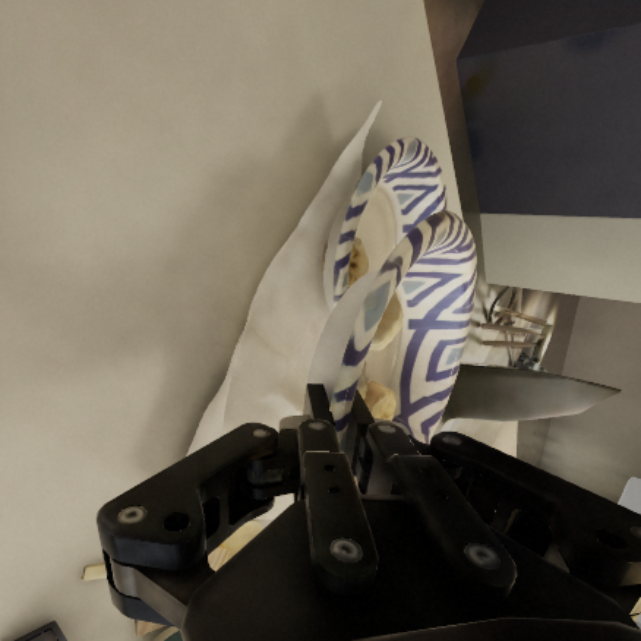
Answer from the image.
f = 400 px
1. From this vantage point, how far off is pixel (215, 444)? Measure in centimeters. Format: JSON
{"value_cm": 10}
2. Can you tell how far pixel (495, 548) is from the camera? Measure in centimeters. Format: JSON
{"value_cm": 7}
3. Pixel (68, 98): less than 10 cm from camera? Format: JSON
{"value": false}
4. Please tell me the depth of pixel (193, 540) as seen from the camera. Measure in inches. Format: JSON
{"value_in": 3}
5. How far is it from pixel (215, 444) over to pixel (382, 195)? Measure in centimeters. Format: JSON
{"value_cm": 27}
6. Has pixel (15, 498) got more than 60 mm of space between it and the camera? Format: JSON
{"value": true}
